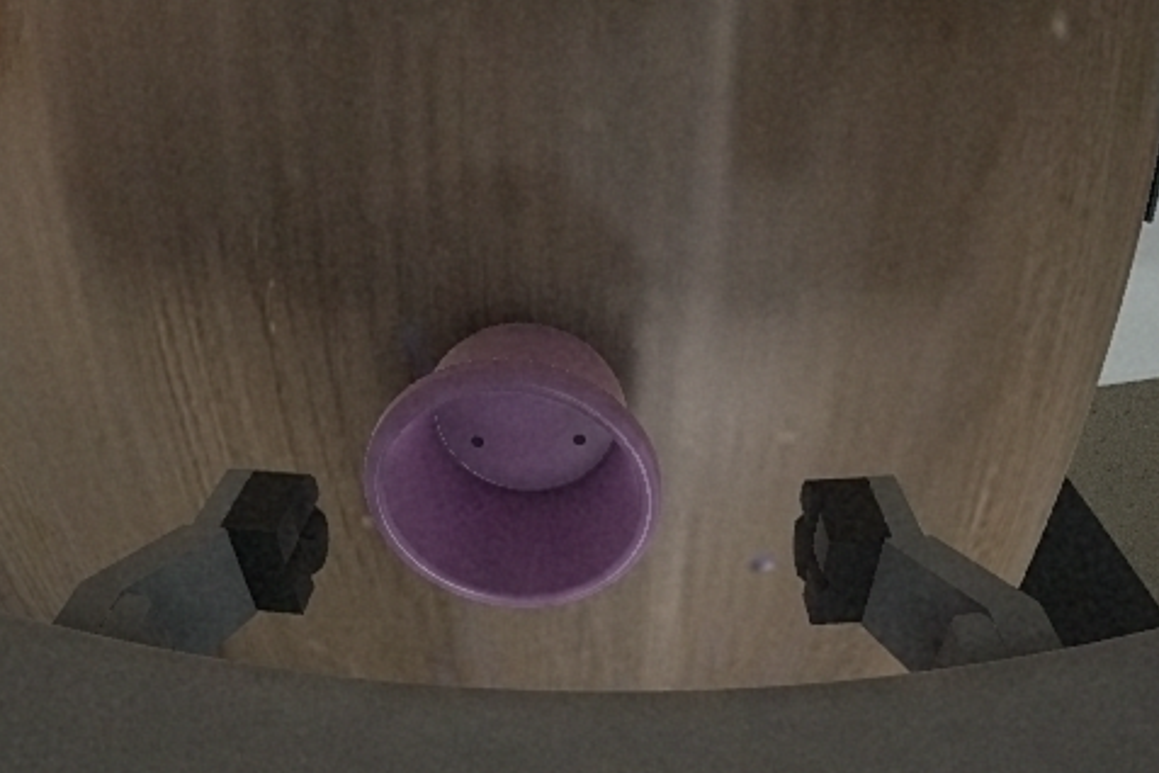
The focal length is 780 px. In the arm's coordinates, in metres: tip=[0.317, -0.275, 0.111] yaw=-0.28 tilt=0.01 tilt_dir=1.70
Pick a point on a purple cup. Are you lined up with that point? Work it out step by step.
Purple cup: at (450, 460)
Where the gripper would land: (572, 354)
Gap right in the picture ≈ -0.030 m
Gap up in the picture ≈ -0.028 m
Picture right, in the arm's axes = (cos(yaw), sin(yaw)) = (cos(-0.28), sin(-0.28)) = (0.961, -0.276)
Picture up, in the arm's axes = (-sin(yaw), cos(yaw)) = (0.276, 0.961)
Move = gap right · picture right + gap up · picture up = -0.030 · (0.961, -0.276) + (-0.028) · (0.276, 0.961) = (-0.037, -0.019) m
Goal = tip + move = (0.317, -0.275) + (-0.037, -0.019) = (0.280, -0.294) m
Distance to move = √((-0.037)² + (-0.019)²) = 0.042 m
Lined up (within 0.02 m)? 0.042 ≥ 0.02, so no
